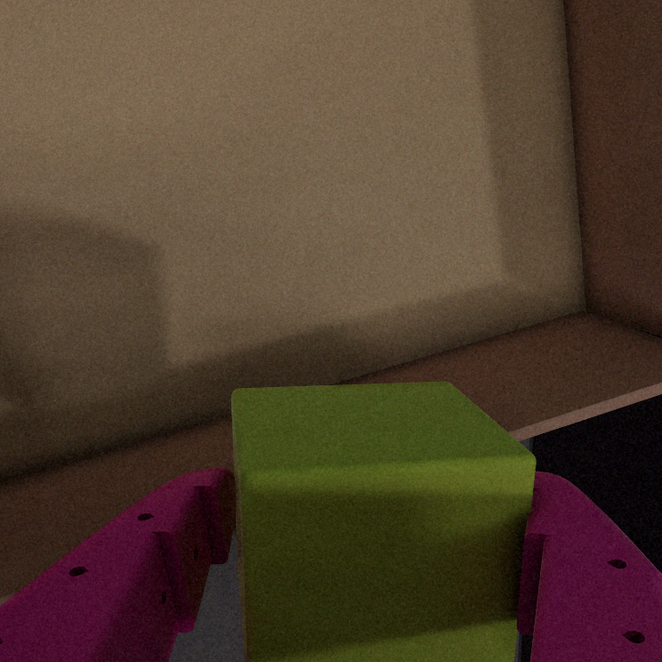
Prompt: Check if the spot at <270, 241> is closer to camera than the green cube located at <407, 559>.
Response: No

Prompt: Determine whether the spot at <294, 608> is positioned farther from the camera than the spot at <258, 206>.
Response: No

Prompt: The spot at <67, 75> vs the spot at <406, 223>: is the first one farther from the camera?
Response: No

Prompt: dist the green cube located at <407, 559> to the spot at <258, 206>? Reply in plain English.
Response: Roughly 96 mm.

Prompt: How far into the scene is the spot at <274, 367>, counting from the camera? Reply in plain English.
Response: I'd estimate 158 mm.

